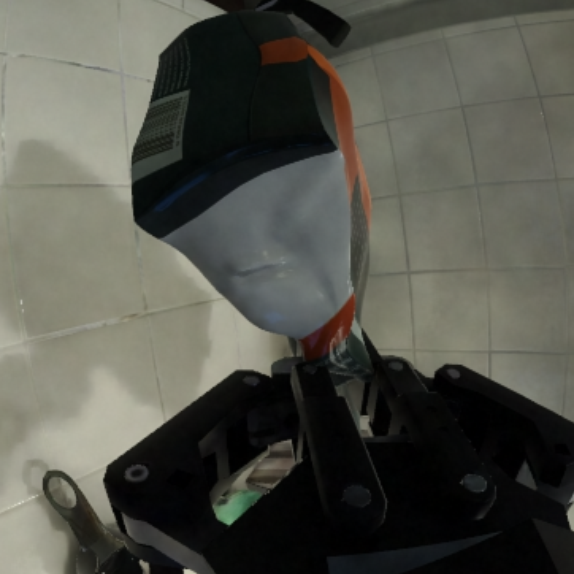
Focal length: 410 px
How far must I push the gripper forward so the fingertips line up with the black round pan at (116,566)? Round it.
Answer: 0.04 metres
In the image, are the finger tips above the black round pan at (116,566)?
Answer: Yes
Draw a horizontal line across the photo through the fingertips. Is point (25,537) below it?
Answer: Yes
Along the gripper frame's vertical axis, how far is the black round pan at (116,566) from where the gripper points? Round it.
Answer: 0.23 metres down
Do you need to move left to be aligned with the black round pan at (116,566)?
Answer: Yes
